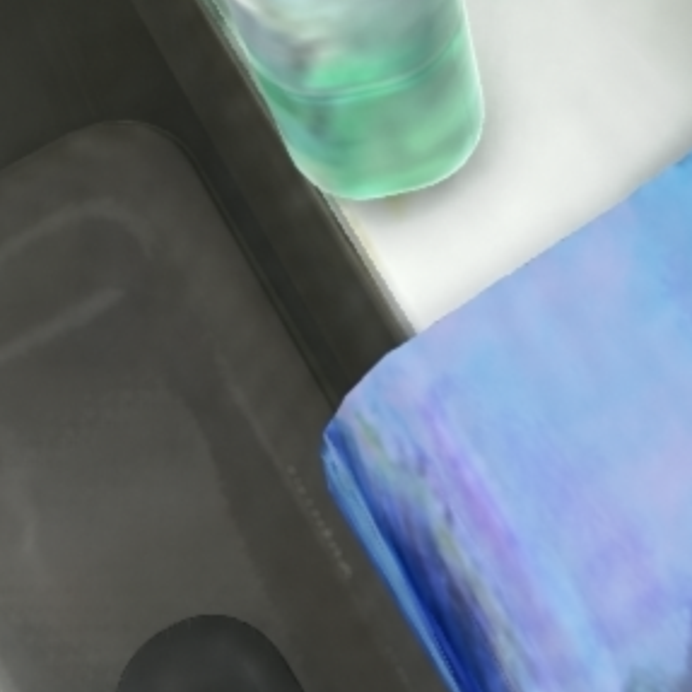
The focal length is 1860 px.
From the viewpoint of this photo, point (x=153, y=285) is 0.648 meters away.
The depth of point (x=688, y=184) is 0.355 meters.
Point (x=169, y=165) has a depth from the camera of 0.663 meters.
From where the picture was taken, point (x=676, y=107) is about 0.366 meters away.
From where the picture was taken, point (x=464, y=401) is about 0.349 meters away.
